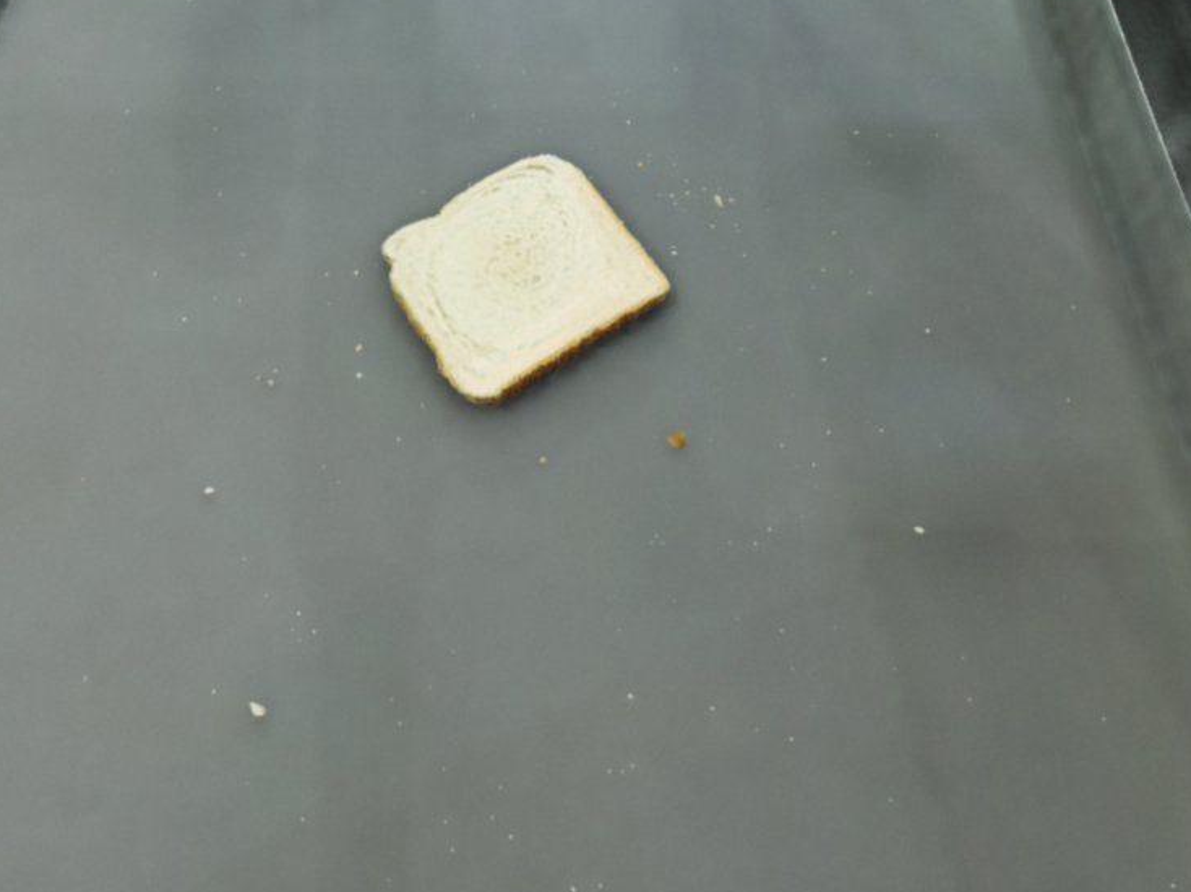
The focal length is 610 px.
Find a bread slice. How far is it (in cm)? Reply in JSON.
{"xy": [485, 260], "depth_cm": 27.8}
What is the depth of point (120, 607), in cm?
24.1
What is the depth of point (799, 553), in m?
0.238
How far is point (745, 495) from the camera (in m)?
0.247
